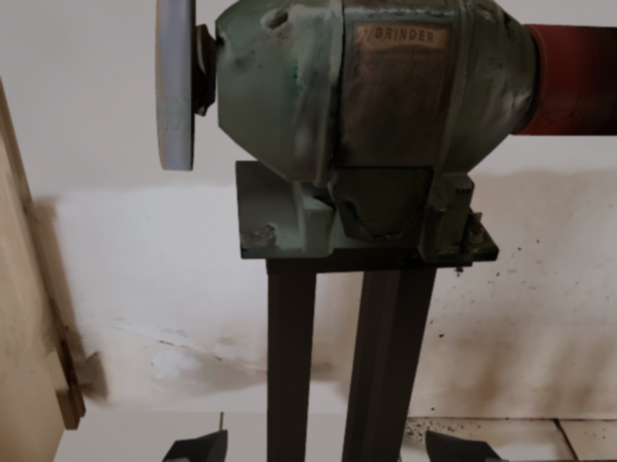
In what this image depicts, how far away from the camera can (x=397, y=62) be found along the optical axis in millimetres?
358

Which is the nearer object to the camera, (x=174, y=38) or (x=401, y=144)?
(x=174, y=38)

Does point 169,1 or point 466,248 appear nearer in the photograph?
point 169,1

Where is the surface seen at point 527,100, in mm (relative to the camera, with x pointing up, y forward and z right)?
(90, 407, 151)

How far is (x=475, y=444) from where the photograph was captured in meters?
0.18

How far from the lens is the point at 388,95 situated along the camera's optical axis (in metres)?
0.37

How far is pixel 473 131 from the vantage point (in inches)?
15.42

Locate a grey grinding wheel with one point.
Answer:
[186, 85]

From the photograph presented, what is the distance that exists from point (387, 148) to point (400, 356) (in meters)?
0.21

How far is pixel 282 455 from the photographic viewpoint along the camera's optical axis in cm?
57.2

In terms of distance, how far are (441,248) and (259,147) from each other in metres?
0.15

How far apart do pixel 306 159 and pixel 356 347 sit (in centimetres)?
31.3

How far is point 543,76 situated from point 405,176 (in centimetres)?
11.6

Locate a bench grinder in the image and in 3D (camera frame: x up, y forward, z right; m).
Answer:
(422, 105), at (0.080, 0.375, 0.072)

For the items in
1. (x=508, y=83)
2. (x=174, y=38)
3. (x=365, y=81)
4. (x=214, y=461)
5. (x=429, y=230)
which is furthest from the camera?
(x=429, y=230)

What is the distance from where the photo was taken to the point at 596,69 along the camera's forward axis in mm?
404

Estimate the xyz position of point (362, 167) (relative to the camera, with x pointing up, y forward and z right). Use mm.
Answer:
(42, 394, 36)

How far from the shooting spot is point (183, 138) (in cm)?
36.0

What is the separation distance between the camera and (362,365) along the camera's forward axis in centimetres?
62.6
